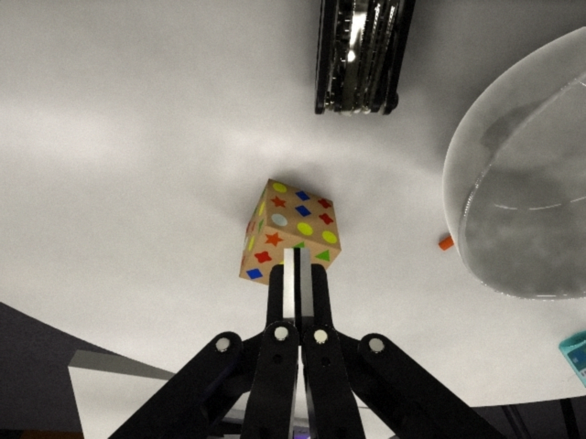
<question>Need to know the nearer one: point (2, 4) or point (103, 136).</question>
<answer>point (2, 4)</answer>
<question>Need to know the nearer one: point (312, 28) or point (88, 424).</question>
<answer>point (312, 28)</answer>
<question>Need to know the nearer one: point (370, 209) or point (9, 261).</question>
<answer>point (370, 209)</answer>
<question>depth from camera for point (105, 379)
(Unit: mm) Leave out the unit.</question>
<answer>451</answer>
